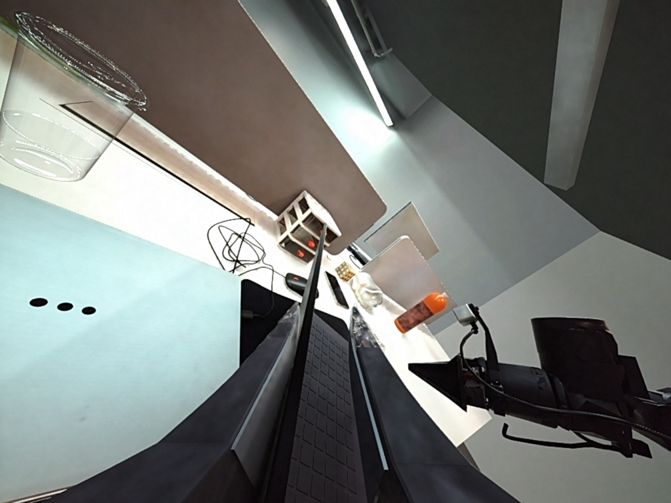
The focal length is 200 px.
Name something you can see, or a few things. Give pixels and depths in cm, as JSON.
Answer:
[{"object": "clear cup", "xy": [47, 114], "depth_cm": 20.4}, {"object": "black cable", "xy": [248, 317], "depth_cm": 31.8}, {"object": "orange bottle", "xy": [430, 304], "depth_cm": 97.6}]

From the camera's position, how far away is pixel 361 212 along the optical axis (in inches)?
32.13

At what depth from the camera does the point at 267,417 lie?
0.204ft

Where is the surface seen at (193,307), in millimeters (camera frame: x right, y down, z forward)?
(-182, 72, 252)

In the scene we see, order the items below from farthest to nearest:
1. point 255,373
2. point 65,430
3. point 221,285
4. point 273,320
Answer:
point 273,320
point 221,285
point 65,430
point 255,373

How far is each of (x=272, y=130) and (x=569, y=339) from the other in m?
0.699

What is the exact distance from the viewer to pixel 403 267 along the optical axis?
113.1 centimetres

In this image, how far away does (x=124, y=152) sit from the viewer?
0.371 meters

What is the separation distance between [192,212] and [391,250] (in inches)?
33.01

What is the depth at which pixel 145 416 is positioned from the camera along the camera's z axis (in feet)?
0.529

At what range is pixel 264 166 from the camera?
598mm

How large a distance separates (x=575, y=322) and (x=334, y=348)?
0.374 meters

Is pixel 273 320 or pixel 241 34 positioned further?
pixel 241 34

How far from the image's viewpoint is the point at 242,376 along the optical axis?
61mm

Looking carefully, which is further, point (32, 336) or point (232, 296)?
point (232, 296)

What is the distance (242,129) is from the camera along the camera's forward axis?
0.527 metres

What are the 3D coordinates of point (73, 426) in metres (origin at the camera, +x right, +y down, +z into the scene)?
(-0.179, 0.119, 0.134)

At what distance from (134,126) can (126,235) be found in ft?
1.270
